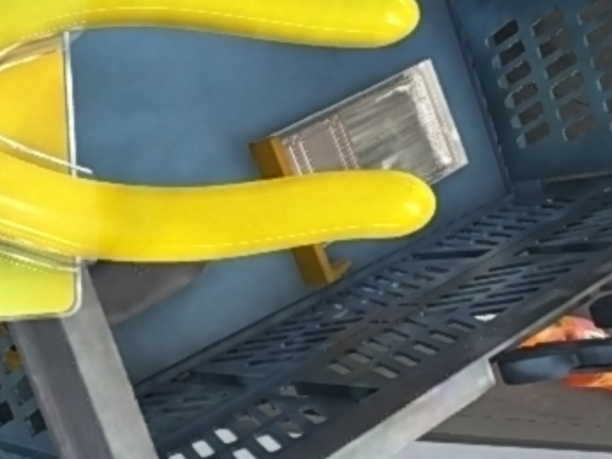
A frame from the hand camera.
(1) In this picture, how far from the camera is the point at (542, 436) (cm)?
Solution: Around 54.0 centimeters.
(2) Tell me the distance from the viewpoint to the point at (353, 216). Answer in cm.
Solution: Around 20.0 centimeters.
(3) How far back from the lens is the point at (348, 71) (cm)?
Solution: Around 48.2 centimeters.
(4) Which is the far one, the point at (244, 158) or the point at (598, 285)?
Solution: The point at (244, 158).
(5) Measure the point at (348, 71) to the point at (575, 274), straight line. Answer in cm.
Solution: Around 16.3 centimeters.
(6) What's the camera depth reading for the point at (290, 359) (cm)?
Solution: Around 39.1 centimeters.
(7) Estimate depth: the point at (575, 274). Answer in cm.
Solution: Around 35.9 centimeters.
